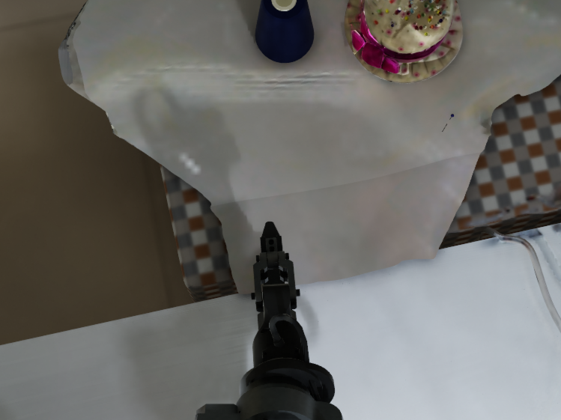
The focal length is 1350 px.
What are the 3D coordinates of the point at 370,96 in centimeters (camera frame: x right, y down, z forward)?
(9.3, -11.8, 139.3)

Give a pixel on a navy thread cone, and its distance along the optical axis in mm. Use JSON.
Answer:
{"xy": [278, 36], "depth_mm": 1321}

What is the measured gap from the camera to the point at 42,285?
2.14m

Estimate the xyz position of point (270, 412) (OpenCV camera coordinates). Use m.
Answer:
(-0.009, 0.168, 1.119)

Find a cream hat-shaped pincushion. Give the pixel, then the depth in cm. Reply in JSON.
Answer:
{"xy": [413, 24], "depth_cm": 132.5}

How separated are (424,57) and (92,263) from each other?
3.076ft

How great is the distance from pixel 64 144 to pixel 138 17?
0.83 metres

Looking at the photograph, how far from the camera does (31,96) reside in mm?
2213

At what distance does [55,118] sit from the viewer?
7.232ft

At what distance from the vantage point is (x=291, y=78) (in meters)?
1.39

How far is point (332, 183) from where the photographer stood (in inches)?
54.69

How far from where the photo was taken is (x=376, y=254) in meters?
1.35

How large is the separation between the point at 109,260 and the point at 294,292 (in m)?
0.99

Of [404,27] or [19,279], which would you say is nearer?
[404,27]

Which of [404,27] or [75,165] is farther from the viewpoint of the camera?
[75,165]

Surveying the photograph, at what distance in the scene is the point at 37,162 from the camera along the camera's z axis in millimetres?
2188

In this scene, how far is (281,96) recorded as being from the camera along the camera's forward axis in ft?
4.61

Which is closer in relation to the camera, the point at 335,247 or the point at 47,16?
the point at 335,247

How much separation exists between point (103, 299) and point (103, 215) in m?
0.14
